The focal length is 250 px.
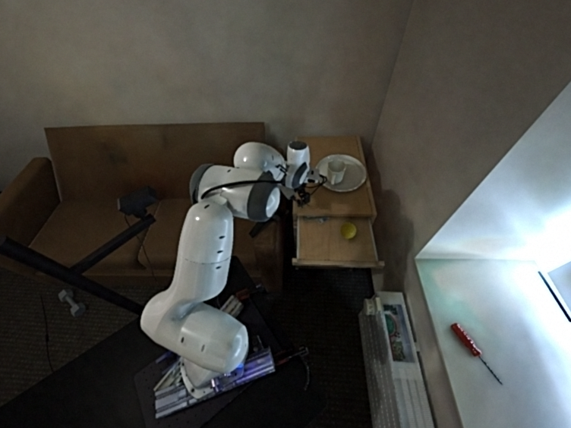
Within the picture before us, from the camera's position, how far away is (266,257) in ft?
4.104

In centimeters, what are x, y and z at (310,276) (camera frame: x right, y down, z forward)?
(15.4, 41.2, 180.9)

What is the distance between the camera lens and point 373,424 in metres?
1.249

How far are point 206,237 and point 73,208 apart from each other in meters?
1.782

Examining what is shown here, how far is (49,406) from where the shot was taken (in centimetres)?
84.7

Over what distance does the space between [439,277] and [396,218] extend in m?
0.316

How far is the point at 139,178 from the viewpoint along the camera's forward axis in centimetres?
161.2

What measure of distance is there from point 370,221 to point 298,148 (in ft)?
1.899

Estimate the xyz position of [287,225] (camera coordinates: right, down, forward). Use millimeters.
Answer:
(-5, 66, 2033)

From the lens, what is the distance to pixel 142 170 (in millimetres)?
1592

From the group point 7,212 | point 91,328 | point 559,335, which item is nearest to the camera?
point 559,335

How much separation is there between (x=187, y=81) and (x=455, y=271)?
154.4 centimetres

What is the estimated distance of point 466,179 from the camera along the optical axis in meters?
0.704

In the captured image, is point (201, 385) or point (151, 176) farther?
point (151, 176)

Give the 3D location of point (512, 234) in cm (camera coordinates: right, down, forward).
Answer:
(74.2, 5.4, 87.4)

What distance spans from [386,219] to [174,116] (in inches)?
54.99

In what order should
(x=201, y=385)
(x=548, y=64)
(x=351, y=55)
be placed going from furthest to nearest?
(x=351, y=55)
(x=201, y=385)
(x=548, y=64)

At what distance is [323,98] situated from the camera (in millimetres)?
1328

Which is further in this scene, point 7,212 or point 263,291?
point 7,212

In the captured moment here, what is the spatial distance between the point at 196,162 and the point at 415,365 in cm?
149.2

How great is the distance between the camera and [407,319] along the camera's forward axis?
108.1cm

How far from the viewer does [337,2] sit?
3.132 ft

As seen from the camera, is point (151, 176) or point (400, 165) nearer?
point (400, 165)
